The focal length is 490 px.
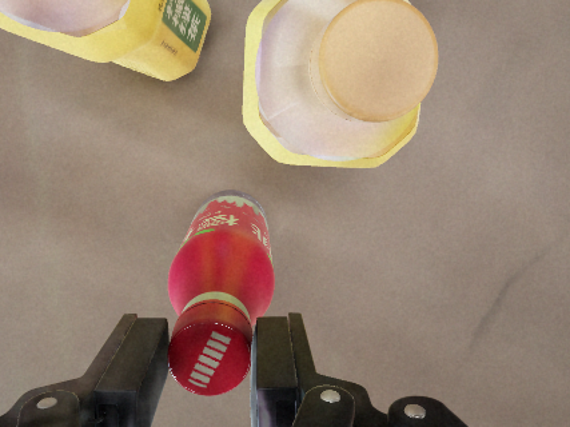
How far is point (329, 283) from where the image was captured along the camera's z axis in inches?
14.06

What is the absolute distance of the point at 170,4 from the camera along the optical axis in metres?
0.196

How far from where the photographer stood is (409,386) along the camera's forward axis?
0.380 metres

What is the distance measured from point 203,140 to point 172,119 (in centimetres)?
2.4

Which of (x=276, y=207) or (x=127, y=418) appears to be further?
(x=276, y=207)

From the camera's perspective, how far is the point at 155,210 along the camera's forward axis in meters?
0.337

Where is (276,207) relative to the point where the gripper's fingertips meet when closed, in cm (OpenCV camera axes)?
(1.9, -4.8, 17.3)

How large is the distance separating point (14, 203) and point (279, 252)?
0.602 feet

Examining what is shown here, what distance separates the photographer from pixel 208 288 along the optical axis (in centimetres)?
17.9

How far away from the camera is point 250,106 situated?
16.5 centimetres

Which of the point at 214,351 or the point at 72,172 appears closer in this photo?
the point at 214,351

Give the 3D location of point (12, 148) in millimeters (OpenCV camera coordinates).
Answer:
(-180, -43, 322)

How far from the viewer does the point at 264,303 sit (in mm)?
210

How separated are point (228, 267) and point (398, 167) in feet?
0.616

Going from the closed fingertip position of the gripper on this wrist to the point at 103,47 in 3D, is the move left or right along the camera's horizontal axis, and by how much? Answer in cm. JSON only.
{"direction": "left", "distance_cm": 3.4}

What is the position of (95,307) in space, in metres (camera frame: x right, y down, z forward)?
(-0.136, 0.067, 0.349)

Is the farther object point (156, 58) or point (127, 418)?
point (156, 58)

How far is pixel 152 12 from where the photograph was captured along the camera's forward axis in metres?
0.162

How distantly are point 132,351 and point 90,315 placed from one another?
233mm

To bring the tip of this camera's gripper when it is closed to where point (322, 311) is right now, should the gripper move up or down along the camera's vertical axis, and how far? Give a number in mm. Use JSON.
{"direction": "down", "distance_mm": 29}

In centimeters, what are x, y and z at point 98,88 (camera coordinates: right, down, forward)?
(-12.2, -8.1, 31.8)

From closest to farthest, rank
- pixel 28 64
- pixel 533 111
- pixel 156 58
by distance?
pixel 156 58 < pixel 28 64 < pixel 533 111

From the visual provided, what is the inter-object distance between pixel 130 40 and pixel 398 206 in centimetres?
23.5

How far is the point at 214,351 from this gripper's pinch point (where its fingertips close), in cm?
1.5

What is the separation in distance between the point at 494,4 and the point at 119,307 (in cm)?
33.2

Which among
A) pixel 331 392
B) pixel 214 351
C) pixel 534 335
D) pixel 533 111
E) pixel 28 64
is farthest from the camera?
pixel 534 335

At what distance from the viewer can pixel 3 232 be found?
0.333 meters
